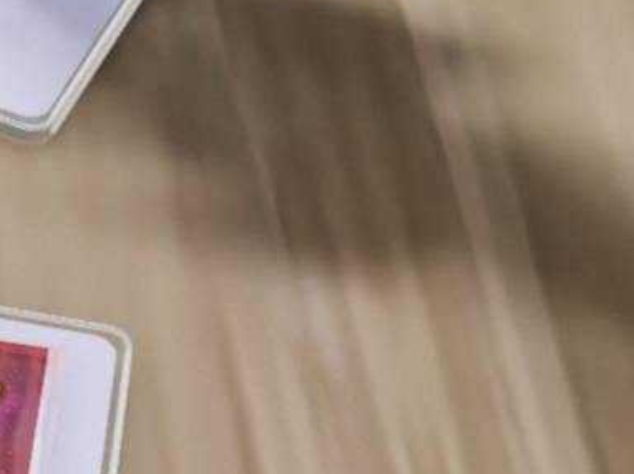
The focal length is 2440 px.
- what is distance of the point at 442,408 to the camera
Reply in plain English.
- Roughly 493 mm.
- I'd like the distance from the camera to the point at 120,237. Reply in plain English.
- It's roughly 511 mm from the lens.
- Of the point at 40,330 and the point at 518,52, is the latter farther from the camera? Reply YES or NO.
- YES
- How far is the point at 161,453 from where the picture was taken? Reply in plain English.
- 467 mm from the camera.
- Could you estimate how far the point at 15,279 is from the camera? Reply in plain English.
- Somewhere near 495 mm.
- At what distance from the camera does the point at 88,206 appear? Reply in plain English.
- About 517 mm from the camera.
